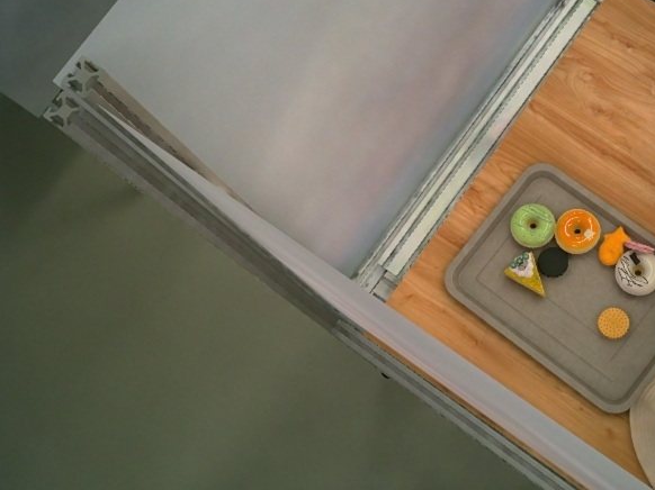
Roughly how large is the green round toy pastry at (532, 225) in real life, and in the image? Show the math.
True span ≈ 6.9 cm
Endpoints: (510, 225), (555, 225)
Span in the image = 555 - 510 = 45 px
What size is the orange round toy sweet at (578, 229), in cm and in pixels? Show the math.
True span ≈ 6.9 cm
Endpoints: (561, 247), (593, 215)
Span in the image = sqrt((593 - 561)^2 + (247 - 215)^2) = 45 px
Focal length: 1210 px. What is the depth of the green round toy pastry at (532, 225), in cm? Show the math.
Depth = focal length * true span / span in the image = 1210 * 6.9 / 45 = 185.5 cm
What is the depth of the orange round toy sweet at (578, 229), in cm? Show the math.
Depth = focal length * true span / span in the image = 1210 * 6.9 / 45 = 185.5 cm
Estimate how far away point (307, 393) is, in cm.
264.5
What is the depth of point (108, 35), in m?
1.057
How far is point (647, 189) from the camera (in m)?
1.877
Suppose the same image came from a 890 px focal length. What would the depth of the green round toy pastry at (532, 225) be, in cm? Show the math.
Depth = focal length * true span / span in the image = 890 * 6.9 / 45 = 136.5 cm
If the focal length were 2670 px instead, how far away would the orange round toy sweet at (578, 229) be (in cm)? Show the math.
Depth = focal length * true span / span in the image = 2670 * 6.9 / 45 = 409.4 cm
